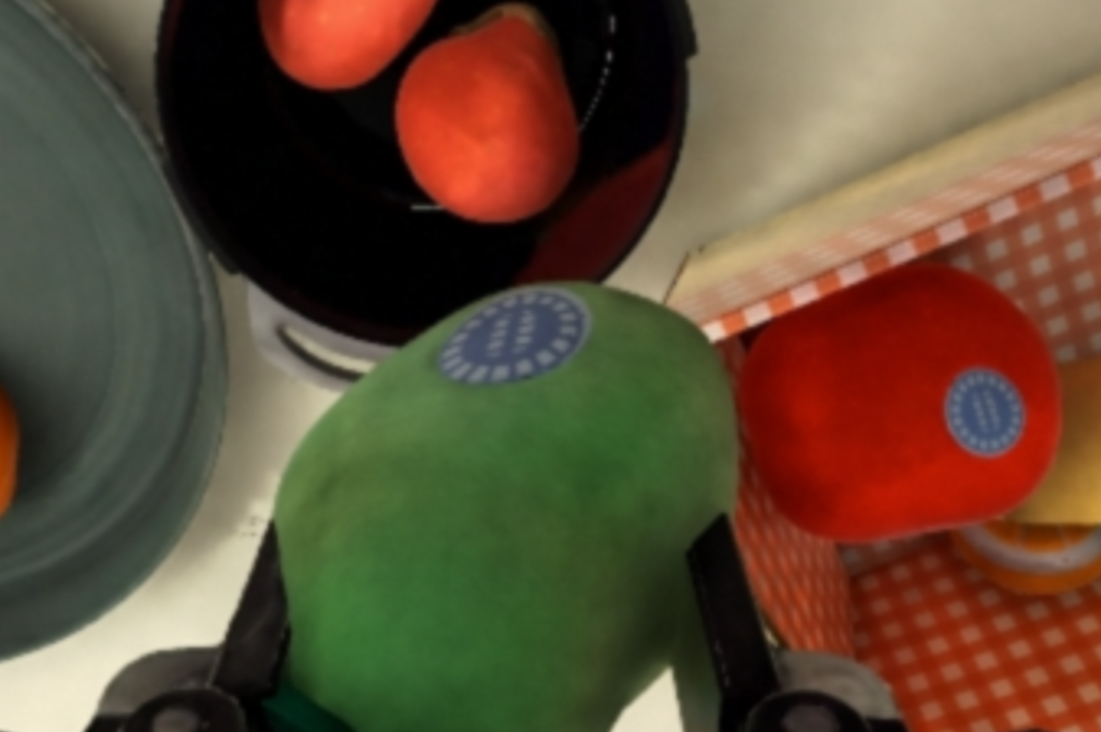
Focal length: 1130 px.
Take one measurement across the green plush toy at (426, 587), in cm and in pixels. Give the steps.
Actual size: about 4.9 cm
Edges: (281, 482), (614, 724)
Size in the image = sqrt((614 - 281)^2 + (724 - 482)^2) = 412 px
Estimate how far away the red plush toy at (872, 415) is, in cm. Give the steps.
Actual size: about 7.9 cm
Edges: (755, 455), (1051, 356)
Size in the image = sqrt((1051 - 755)^2 + (455 - 356)^2) = 312 px
Distance from the camera = focal length * actual size / size in the image = 1130 * 7.9 / 312 = 28.6 cm
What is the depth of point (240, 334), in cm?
35.4
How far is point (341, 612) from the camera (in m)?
0.116
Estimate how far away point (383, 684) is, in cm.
11.1
